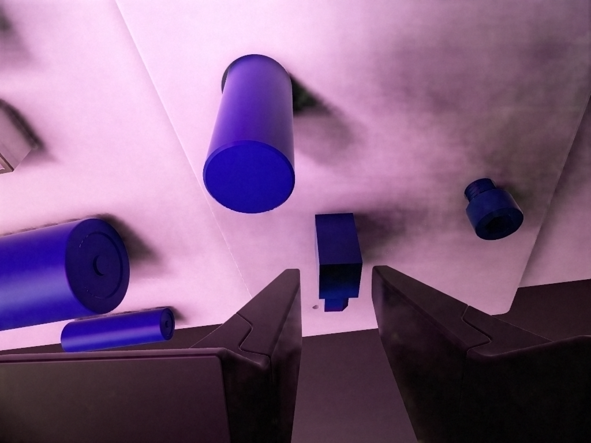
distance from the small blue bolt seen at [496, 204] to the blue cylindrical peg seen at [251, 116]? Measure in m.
0.073 metres

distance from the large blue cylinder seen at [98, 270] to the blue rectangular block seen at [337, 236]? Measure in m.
0.082 metres

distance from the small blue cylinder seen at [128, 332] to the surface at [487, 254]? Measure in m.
0.153 metres

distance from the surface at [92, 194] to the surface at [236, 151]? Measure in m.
0.091 metres

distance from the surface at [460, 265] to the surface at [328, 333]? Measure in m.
0.066 metres

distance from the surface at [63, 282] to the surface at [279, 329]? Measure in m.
0.083 metres

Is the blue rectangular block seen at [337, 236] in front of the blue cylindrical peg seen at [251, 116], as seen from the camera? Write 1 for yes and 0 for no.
0

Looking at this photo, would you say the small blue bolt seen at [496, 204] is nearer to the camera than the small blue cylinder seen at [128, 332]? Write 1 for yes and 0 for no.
1

